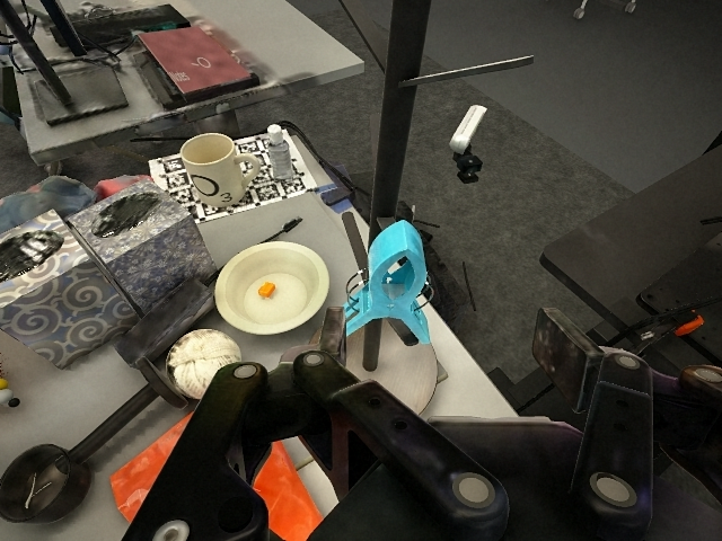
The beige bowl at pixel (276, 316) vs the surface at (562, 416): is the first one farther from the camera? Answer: no
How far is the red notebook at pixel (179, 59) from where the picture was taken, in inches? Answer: 37.8
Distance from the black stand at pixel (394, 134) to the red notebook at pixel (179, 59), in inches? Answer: 37.2
